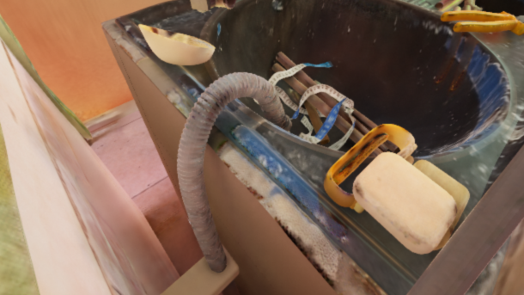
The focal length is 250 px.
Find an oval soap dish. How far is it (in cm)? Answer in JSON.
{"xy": [179, 55], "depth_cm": 28.9}
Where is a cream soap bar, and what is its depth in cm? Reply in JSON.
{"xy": [412, 197], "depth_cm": 18.0}
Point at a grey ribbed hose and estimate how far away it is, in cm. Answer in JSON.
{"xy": [201, 229], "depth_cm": 27.8}
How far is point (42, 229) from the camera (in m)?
0.147
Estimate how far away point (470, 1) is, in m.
0.737
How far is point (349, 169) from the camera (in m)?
0.223
